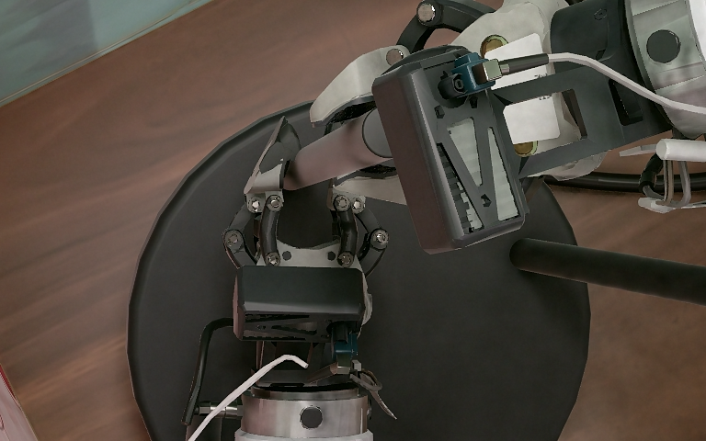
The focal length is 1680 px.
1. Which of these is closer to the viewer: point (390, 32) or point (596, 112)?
Point (596, 112).
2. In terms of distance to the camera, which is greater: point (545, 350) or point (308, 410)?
Point (545, 350).
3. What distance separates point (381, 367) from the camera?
113.1 cm.
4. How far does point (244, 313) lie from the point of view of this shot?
87.3 cm.
